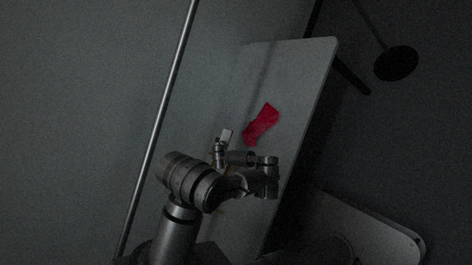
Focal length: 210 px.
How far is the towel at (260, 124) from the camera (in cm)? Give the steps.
Real span ~ 31.1 cm
Opposite edges: (244, 144), (274, 108)
Span in the image = sqrt((274 - 244)**2 + (144 - 108)**2) = 47 px
Distance = focal length * real span / span in the image = 210 * 31.1 / 47 = 139.0 cm
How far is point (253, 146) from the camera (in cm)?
133.9
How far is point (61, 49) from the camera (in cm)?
104.5
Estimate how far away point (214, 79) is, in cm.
159.8
